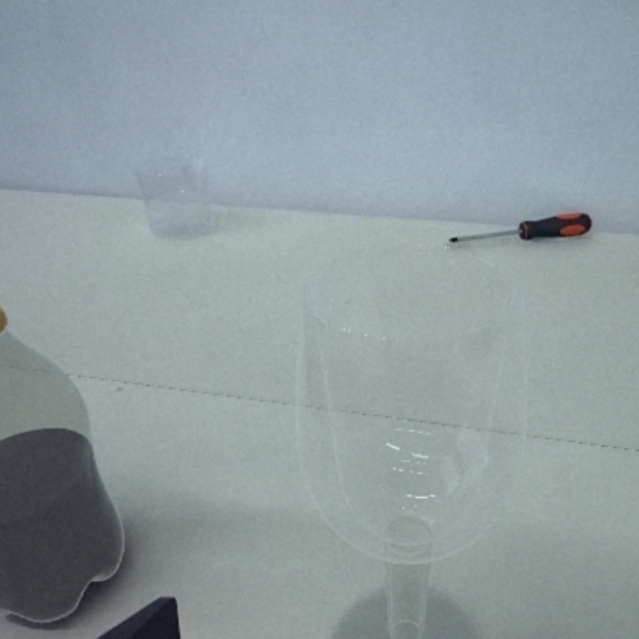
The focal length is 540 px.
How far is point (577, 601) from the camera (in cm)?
25.0
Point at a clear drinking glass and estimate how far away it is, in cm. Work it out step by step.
Pixel: (177, 187)
Edges: (142, 200), (211, 194)
Span in pixels = √((211 - 142)² + (200 - 194)²) = 69 px
Actual span ≈ 7.6 cm
Distance from the camera = focal length × actual span / span in pixels = 540 × 7.6 / 69 = 59.5 cm
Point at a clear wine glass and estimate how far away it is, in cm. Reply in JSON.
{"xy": [406, 330], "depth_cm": 17.7}
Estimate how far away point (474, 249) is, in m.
0.620
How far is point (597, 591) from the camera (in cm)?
25.4
